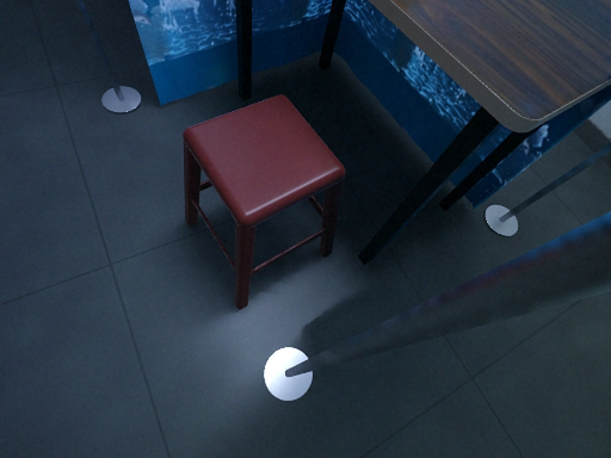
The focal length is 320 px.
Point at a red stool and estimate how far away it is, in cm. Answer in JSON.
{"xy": [270, 149], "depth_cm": 69.9}
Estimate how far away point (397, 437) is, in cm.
90.6
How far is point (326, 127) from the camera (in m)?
1.377
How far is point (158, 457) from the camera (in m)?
0.804
